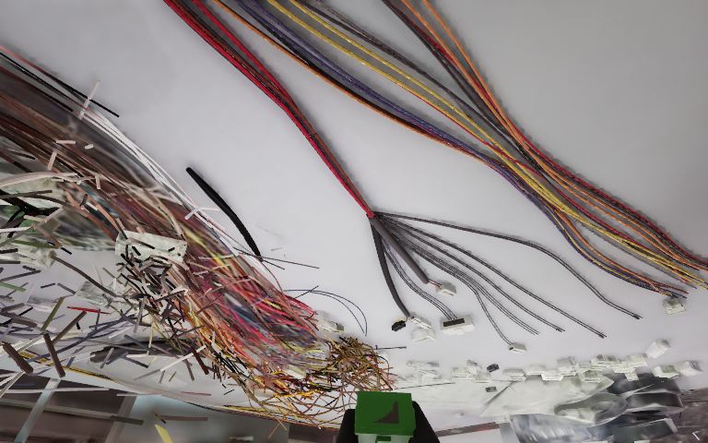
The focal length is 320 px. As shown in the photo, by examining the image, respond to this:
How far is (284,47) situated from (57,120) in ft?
0.420

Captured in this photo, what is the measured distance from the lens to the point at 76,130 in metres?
0.175

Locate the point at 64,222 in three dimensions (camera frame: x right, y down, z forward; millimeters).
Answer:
(-206, 1, 231)

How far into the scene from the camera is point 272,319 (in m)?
0.329

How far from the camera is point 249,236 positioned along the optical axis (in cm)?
25.6

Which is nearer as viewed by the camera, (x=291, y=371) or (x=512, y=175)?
(x=512, y=175)

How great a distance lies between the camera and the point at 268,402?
0.380m

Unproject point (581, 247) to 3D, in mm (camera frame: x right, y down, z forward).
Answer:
(179, 21, 256)

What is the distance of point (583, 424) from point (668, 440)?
35.2 centimetres

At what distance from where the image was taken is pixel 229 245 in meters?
0.205

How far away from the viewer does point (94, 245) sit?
25.5 centimetres

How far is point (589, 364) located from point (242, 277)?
0.475 metres

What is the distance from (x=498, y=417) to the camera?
675 mm

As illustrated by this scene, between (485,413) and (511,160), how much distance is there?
0.587m

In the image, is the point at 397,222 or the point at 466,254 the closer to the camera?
the point at 397,222

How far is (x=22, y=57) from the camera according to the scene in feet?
0.508

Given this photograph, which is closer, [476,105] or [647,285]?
[476,105]
